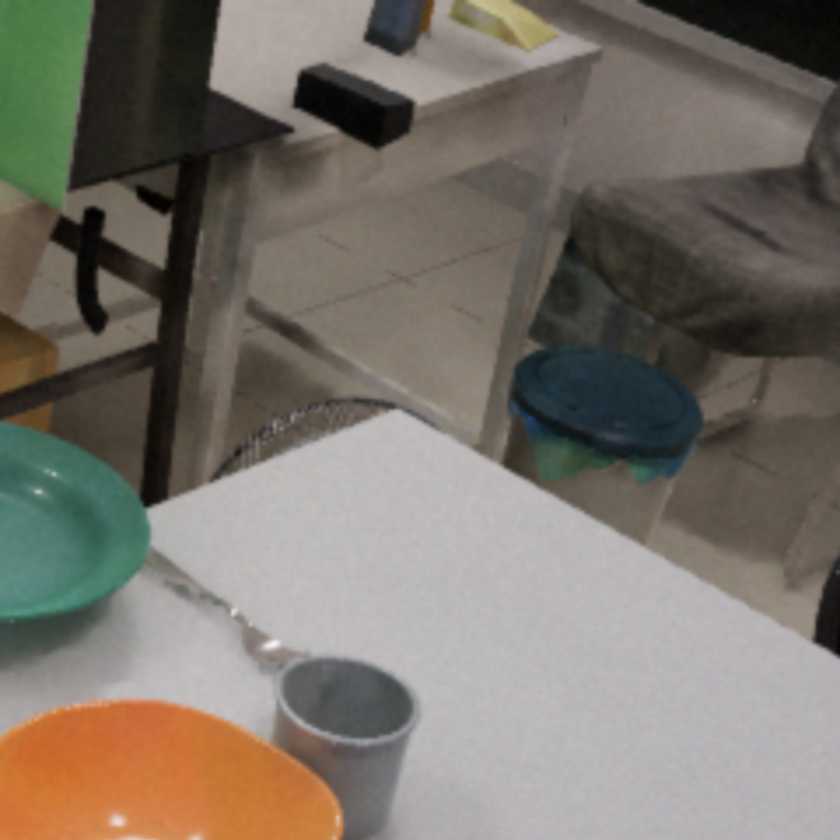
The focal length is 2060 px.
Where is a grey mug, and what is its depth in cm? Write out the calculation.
Location: (351, 733)
Edges: (273, 728), (402, 764)
Apparent span = √((402 − 273)² + (764 − 728)²) = 134 px
True span ≈ 7.9 cm
Depth = focal length × true span / apparent span = 2060 × 7.9 / 134 = 121.4 cm
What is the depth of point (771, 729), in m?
1.424
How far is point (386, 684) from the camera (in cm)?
125.6
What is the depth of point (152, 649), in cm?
137.3
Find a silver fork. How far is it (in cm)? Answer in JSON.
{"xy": [267, 645], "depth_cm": 139.4}
